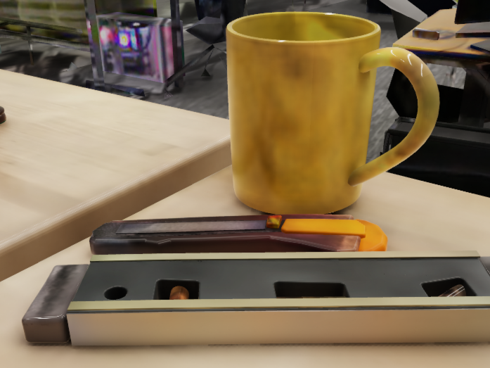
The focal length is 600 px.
In reality, the yellow mug at pixel (326,65) is 11.4 cm wide.
Of the yellow mug at pixel (326,65) and the long rectangular bar at pixel (109,292), the one farther from the camera is the yellow mug.
In the real scene, the long rectangular bar at pixel (109,292) and the yellow mug at pixel (326,65) are separated by 15.5 cm, point to point.
